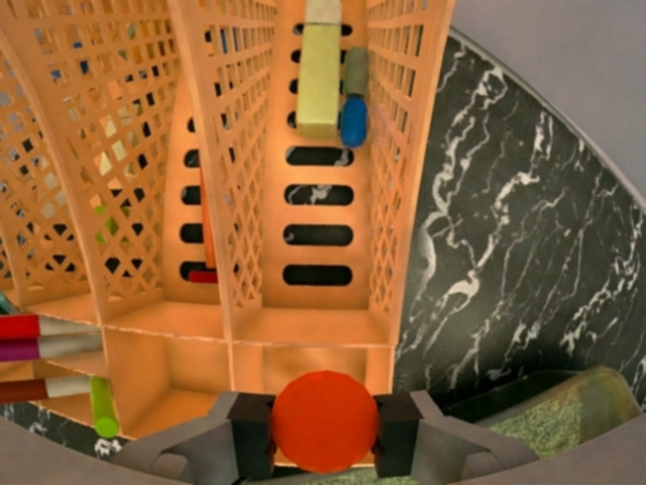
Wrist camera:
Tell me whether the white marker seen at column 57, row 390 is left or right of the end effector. left
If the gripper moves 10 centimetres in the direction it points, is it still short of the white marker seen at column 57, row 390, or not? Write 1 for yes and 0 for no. 0
